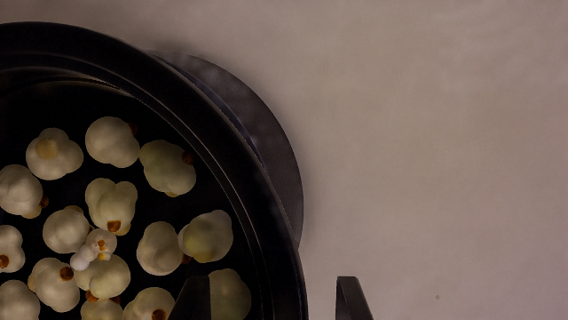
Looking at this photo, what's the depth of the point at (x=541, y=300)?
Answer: About 227 millimeters.
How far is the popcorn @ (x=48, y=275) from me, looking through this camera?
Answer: About 211 millimeters.
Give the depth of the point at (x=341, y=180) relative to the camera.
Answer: About 242 millimeters.
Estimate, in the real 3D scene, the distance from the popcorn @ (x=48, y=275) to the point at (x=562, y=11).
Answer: About 236 millimeters.
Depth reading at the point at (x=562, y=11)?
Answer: About 206 millimeters.
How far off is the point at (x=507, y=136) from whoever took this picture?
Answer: About 219 millimeters.
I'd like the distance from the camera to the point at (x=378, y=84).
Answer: About 230 millimeters.
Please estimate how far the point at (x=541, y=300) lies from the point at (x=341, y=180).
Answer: About 103 millimeters.
